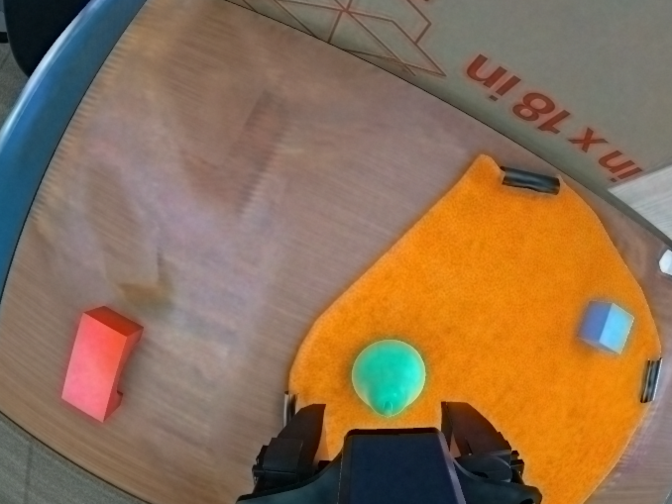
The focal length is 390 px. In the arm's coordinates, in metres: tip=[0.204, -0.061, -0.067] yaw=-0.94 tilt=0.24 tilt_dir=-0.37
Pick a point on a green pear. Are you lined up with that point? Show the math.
Green pear: pixel (387, 372)
Where the gripper would land: (377, 409)
Error right in the picture ≈ 0.007 m
Error up in the picture ≈ 0.016 m
Picture right, in the arm's axes = (cos(yaw), sin(yaw)) = (cos(-0.94), sin(-0.94)) = (0.590, -0.808)
Picture up, in the arm's axes = (-sin(yaw), cos(yaw)) = (0.808, 0.590)
Move = error right · picture right + error up · picture up = 0.007 · (0.590, -0.808) + 0.016 · (0.808, 0.590) = (0.017, 0.004) m
Goal = tip + move = (0.204, -0.061) + (0.017, 0.004) = (0.221, -0.057) m
Distance to move = √(0.017² + 0.004²) = 0.017 m
Lined up (within 0.02 m)? 0.017 < 0.02, so yes
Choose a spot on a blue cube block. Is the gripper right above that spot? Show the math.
Blue cube block: pixel (606, 319)
Where the gripper would land: (377, 409)
Error right in the picture ≈ 0.170 m
Error up in the picture ≈ 0.027 m
Picture right, in the arm's axes = (cos(yaw), sin(yaw)) = (cos(-0.94), sin(-0.94)) = (0.590, -0.808)
Picture up, in the arm's axes = (-sin(yaw), cos(yaw)) = (0.808, 0.590)
Move = error right · picture right + error up · picture up = 0.170 · (0.590, -0.808) + 0.027 · (0.808, 0.590) = (0.122, -0.121) m
Goal = tip + move = (0.204, -0.061) + (0.122, -0.121) = (0.326, -0.182) m
Distance to move = √(0.122² + (-0.121)²) = 0.172 m
Lined up (within 0.02 m)? 0.172 ≥ 0.02, so no
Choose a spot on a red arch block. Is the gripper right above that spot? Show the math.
Red arch block: pixel (101, 341)
Where the gripper would land: (377, 409)
Error right in the picture ≈ -0.145 m
Error up in the picture ≈ 0.025 m
Picture right, in the arm's axes = (cos(yaw), sin(yaw)) = (cos(-0.94), sin(-0.94)) = (0.590, -0.808)
Picture up, in the arm's axes = (-sin(yaw), cos(yaw)) = (0.808, 0.590)
Move = error right · picture right + error up · picture up = -0.145 · (0.590, -0.808) + 0.025 · (0.808, 0.590) = (-0.065, 0.132) m
Goal = tip + move = (0.204, -0.061) + (-0.065, 0.132) = (0.139, 0.071) m
Distance to move = √((-0.065)² + 0.132²) = 0.147 m
Lined up (within 0.02 m)? 0.147 ≥ 0.02, so no
